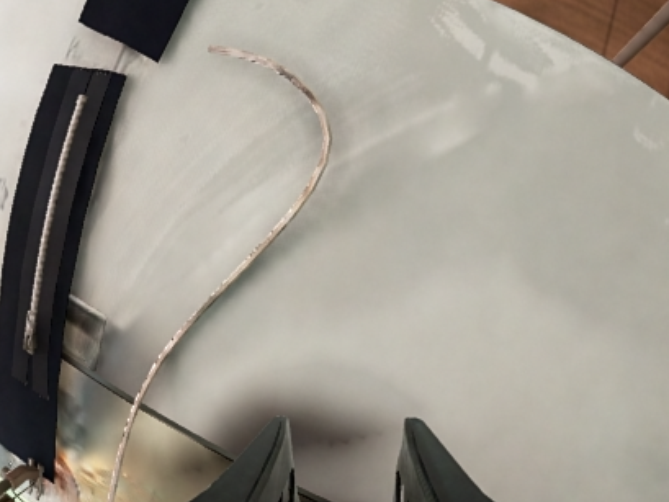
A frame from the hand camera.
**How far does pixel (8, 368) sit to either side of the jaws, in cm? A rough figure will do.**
Around 20 centimeters to the left.

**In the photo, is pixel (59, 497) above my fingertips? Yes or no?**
No.

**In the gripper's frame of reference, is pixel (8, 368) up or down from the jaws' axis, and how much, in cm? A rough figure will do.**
It's 6 centimeters down.

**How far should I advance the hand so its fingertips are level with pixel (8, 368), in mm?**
Looks like 92 millimeters.

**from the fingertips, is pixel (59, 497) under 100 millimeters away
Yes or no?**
No

